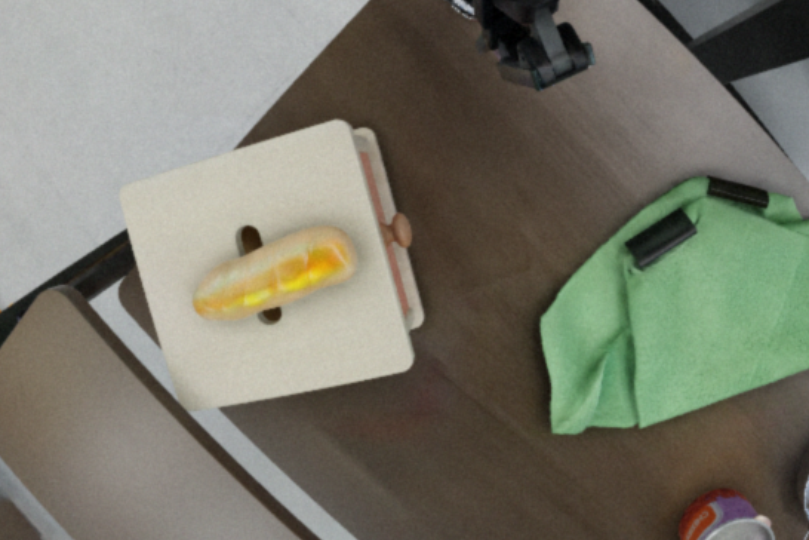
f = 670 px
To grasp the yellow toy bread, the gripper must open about 3.3 cm.
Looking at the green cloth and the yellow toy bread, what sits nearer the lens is the yellow toy bread.
